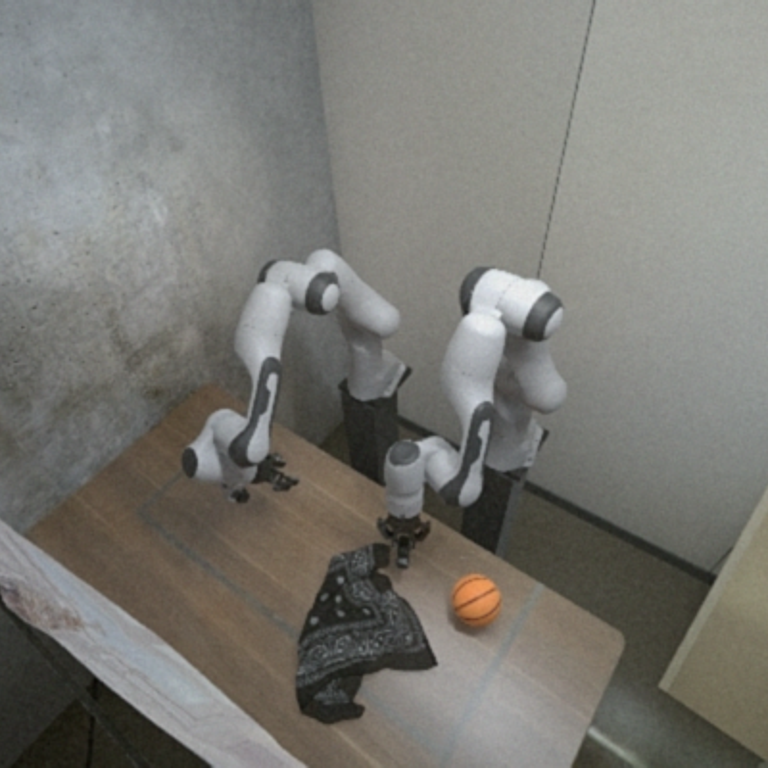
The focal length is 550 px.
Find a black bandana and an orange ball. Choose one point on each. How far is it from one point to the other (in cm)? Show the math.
Black bandana: at (365, 600), depth ≈ 138.1 cm
Orange ball: at (467, 600), depth ≈ 127.0 cm
Gap across the image ≈ 23.8 cm
Depth gap = 138.1 - 127.0 = 11.1 cm
Straight-line distance = √(gap across the image² + depth gap²) = √(23.8² + 11.1²) = 26.3 cm
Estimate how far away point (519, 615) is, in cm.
134.1
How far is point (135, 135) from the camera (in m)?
1.39
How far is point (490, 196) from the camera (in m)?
1.70
